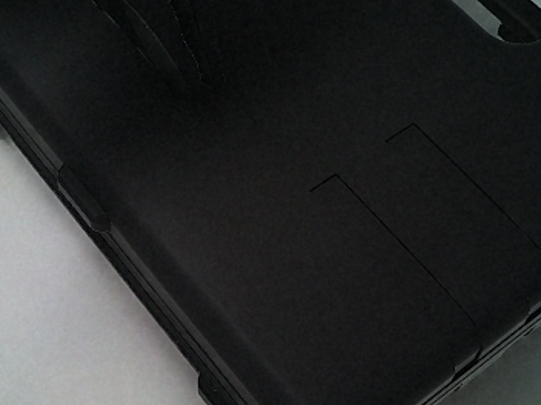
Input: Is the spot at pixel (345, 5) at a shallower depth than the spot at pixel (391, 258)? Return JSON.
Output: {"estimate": false}
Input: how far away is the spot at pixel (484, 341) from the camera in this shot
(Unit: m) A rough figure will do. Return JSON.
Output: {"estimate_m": 0.37}
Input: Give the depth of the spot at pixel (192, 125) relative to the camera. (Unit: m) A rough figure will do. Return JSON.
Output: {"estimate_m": 0.40}
